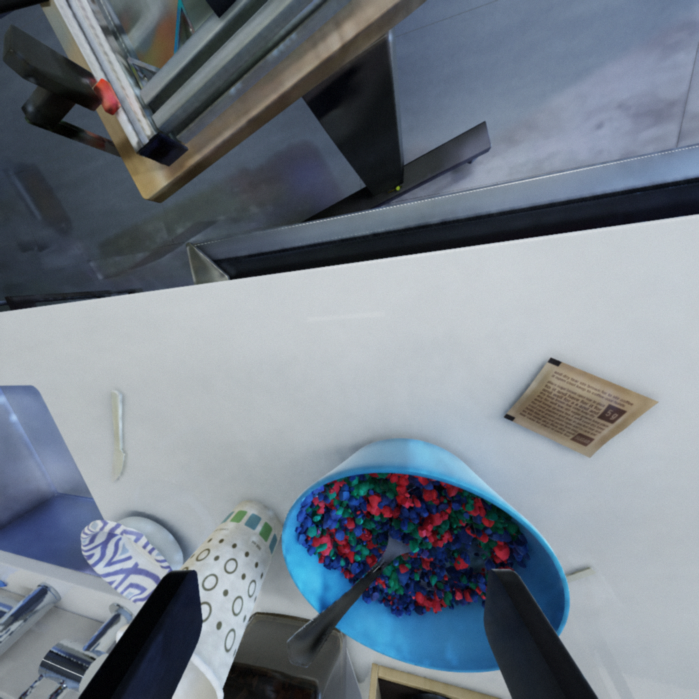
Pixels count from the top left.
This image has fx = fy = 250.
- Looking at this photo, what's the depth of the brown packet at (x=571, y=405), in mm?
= 160
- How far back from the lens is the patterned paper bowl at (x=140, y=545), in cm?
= 28.5
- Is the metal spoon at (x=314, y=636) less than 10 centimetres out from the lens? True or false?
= false
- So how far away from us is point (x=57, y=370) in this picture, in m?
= 0.284
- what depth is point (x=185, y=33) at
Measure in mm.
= 246
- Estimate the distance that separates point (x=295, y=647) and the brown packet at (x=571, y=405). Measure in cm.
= 26.8
